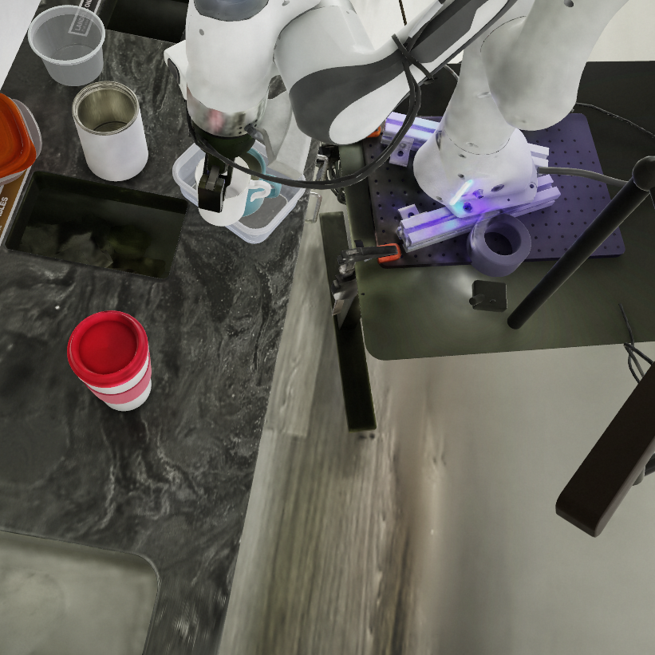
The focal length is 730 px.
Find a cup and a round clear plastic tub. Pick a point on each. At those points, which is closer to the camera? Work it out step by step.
Cup: at (120, 396), depth ≈ 88.1 cm
Round clear plastic tub: at (75, 38), depth ≈ 122.6 cm
Compare the depths: 88.1 < 122.6
Answer: cup
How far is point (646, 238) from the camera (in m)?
1.34
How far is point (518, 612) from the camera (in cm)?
172.1
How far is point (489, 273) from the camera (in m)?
1.26
